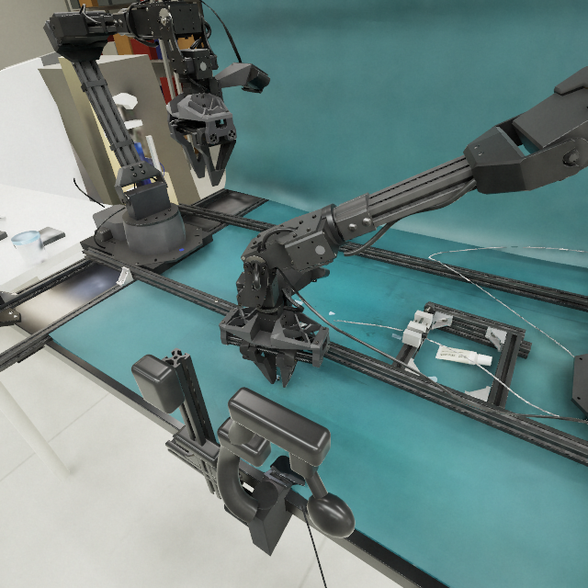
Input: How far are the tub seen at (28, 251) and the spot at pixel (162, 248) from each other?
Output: 36.7 centimeters
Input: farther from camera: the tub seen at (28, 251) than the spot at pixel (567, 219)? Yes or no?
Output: Yes
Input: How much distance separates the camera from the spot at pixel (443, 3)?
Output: 69.7 centimeters
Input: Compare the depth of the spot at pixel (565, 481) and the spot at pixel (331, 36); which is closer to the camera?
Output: The spot at pixel (565, 481)
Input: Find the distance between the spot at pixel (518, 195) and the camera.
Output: 79.4 centimeters
